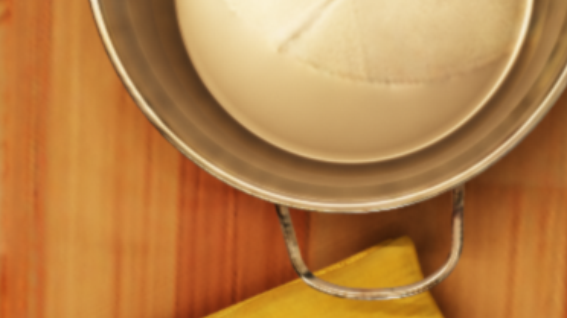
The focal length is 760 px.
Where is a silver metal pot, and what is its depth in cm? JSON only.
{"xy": [249, 28], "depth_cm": 16.8}
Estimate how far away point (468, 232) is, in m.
0.172
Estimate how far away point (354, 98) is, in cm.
16.9
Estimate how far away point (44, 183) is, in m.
0.172
